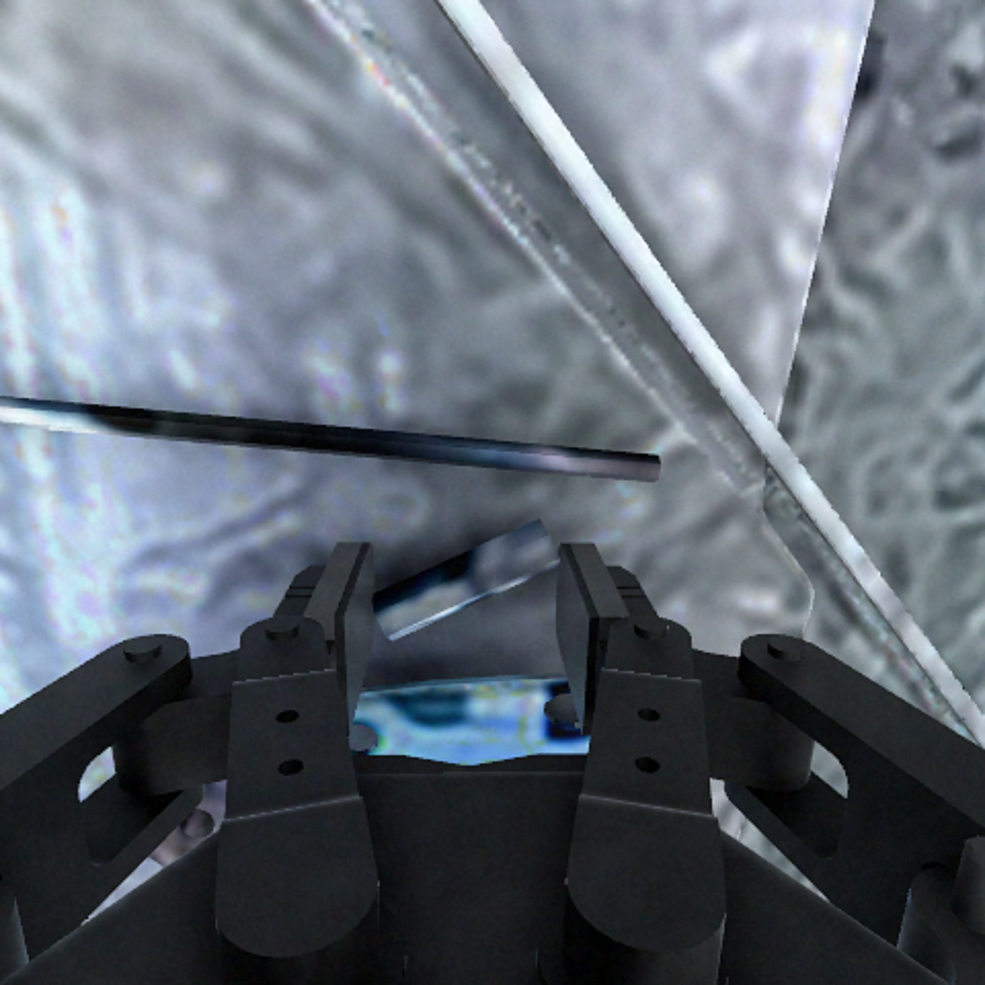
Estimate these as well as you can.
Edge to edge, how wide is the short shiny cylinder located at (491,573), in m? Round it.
0.01 meters
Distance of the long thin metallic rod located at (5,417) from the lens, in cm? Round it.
15 centimeters
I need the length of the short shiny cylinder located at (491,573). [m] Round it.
0.04 meters
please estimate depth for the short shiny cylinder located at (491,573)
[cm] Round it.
15 centimeters
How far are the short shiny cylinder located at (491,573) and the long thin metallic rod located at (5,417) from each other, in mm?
99 millimeters
